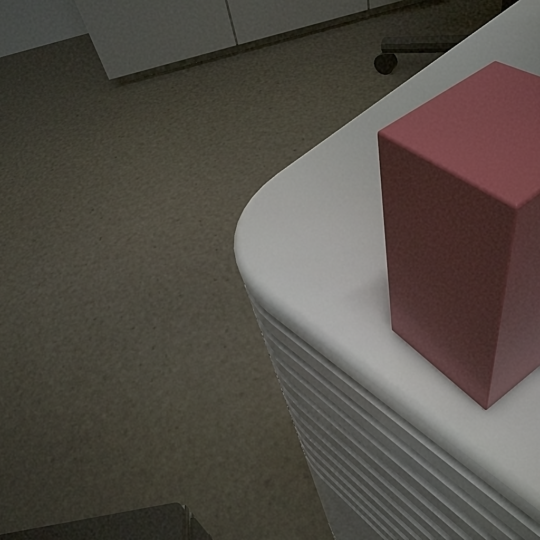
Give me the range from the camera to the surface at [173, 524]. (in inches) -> approximately 20.4 in
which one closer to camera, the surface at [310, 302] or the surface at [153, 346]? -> the surface at [310, 302]
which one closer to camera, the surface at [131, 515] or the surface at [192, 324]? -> the surface at [131, 515]
